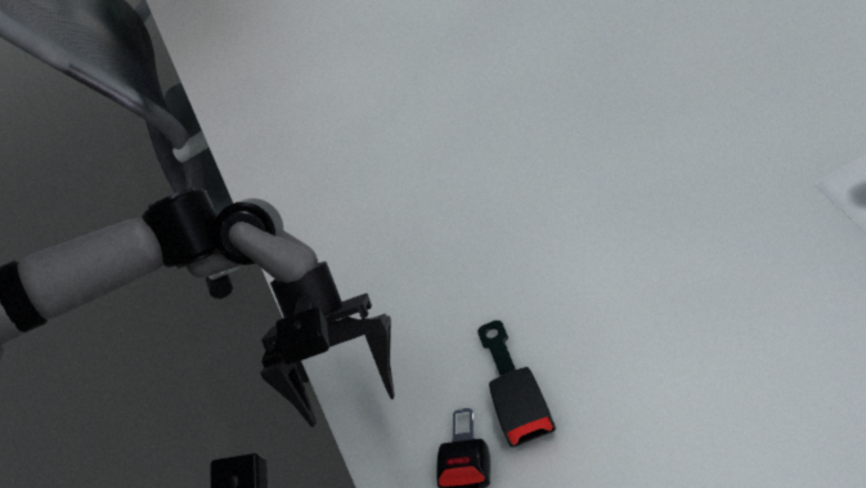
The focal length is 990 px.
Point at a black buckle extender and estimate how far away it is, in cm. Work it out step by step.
Pixel: (454, 469)
Edge pixels: (438, 450), (488, 450)
Size in the image = 488 - 438 = 50 px
Actual size ≈ 4.9 cm
Distance from the camera = focal length · actual size / size in the image = 990 · 4.9 / 50 = 97.0 cm
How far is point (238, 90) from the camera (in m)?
1.44
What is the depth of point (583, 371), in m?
1.01
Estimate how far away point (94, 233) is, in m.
0.91
